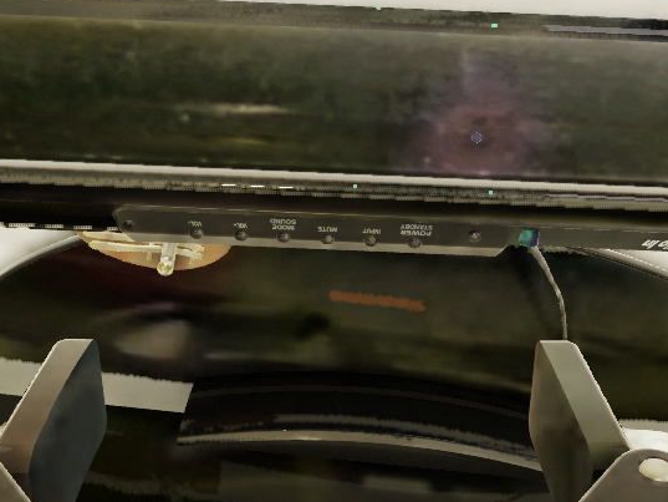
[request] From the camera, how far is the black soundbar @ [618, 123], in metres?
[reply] 0.234 metres
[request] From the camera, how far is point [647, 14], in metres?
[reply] 0.279 metres
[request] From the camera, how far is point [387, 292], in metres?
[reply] 0.346 metres
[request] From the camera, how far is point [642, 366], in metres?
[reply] 0.369 metres
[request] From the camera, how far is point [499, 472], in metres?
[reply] 0.345 metres
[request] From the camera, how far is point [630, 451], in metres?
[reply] 0.120 metres
